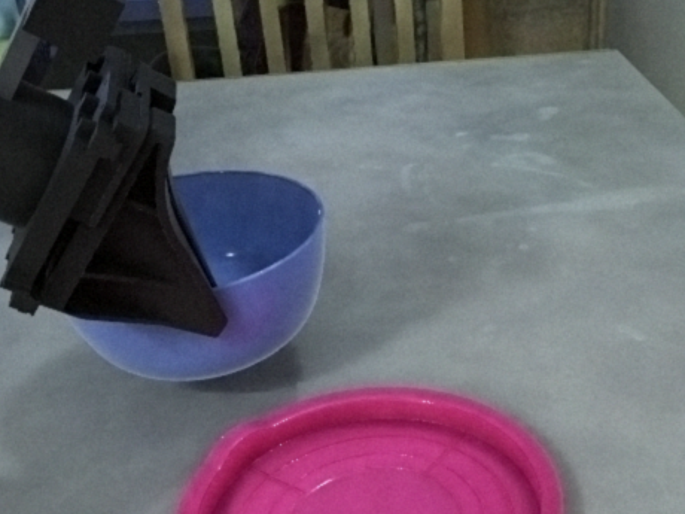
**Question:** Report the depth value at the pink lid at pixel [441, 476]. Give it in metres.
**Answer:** 0.491

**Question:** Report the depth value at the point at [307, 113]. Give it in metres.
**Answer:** 0.955

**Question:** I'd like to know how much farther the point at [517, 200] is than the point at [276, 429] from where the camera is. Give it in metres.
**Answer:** 0.245

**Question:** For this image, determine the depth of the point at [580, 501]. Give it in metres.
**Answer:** 0.465

